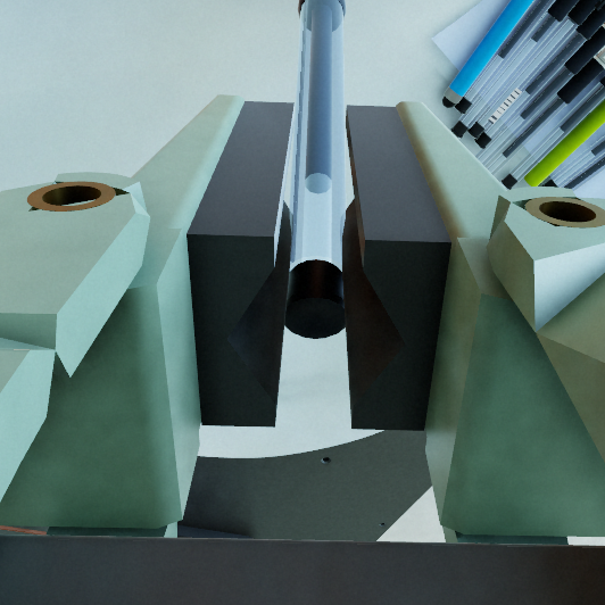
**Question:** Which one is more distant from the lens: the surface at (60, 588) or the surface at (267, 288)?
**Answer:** The surface at (267, 288).

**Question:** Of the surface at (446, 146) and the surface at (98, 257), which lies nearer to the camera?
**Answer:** The surface at (98, 257).

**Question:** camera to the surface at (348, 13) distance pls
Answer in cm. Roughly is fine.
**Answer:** About 38 cm.

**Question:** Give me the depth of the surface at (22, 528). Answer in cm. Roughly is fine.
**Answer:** About 84 cm.

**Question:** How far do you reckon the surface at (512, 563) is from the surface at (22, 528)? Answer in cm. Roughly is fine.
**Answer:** About 94 cm.

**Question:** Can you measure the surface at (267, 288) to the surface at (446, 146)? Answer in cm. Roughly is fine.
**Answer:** About 3 cm.

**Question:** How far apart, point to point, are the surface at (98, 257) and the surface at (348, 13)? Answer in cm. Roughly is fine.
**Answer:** About 38 cm.

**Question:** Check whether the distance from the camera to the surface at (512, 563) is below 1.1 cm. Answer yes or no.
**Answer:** No.

